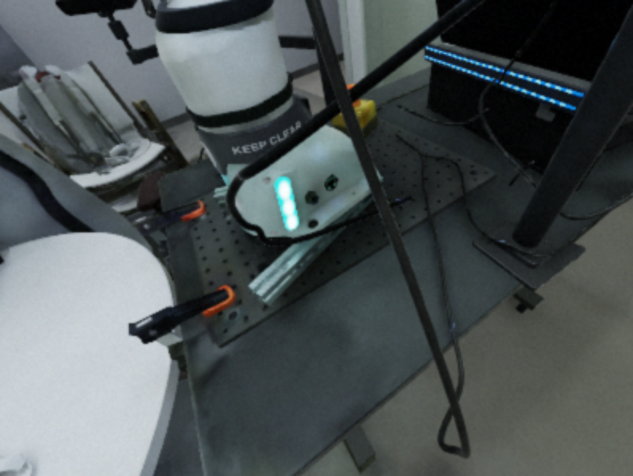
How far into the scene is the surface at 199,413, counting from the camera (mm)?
270
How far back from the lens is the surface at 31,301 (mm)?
584
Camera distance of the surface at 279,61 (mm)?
246
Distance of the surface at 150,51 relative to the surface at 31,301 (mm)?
614
